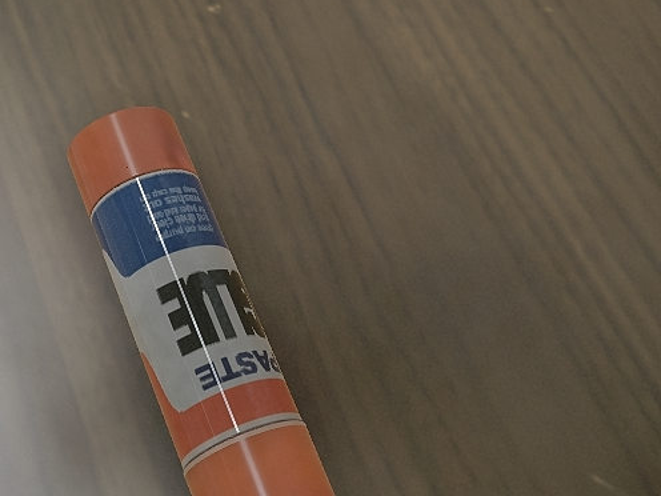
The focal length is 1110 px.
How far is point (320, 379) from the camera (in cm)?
25.3
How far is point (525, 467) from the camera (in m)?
0.25
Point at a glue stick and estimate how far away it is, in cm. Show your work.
Position in the image: (209, 303)
Edges: (121, 301), (231, 256)
Span in the image = √((231 - 121)² + (301 - 256)²) = 119 px
True span ≈ 2.6 cm
Depth = focal length × true span / span in the image = 1110 × 2.6 / 119 = 24.3 cm
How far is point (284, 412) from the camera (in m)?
0.23
